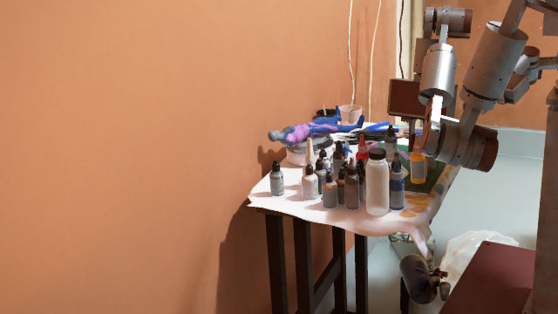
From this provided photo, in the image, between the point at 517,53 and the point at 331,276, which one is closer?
the point at 517,53

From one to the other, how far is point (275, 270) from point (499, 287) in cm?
66.2

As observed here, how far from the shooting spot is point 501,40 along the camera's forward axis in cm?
130.0

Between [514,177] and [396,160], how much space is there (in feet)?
6.747

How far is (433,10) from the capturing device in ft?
5.276

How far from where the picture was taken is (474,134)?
4.736 feet

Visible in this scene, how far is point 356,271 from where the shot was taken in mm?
2319

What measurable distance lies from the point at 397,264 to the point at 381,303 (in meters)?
0.279

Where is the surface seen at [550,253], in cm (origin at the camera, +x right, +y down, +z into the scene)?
(68.3, 24.2, 178.2)

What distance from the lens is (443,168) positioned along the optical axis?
5.943ft

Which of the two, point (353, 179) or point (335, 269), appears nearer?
point (353, 179)

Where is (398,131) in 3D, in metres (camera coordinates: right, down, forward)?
(0.352, -0.076, 2.081)

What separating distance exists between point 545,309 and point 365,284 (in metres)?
0.635

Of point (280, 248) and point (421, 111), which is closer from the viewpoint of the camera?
point (421, 111)

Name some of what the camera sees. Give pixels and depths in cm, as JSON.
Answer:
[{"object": "dark rounded capsule", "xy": [414, 275], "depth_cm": 230.8}, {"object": "yellow paint bottle", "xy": [418, 177], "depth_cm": 170.3}, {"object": "white paint bottle", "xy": [307, 190], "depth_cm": 167.9}, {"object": "large translucent bottle", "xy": [373, 197], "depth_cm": 157.5}, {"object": "tall grey-brown bottle", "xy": [353, 188], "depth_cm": 160.7}, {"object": "small grey paint bottle", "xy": [276, 187], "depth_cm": 171.0}]

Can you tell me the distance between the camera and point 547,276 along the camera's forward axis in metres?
1.808

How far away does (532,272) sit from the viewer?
2.069m

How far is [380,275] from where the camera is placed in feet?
8.800
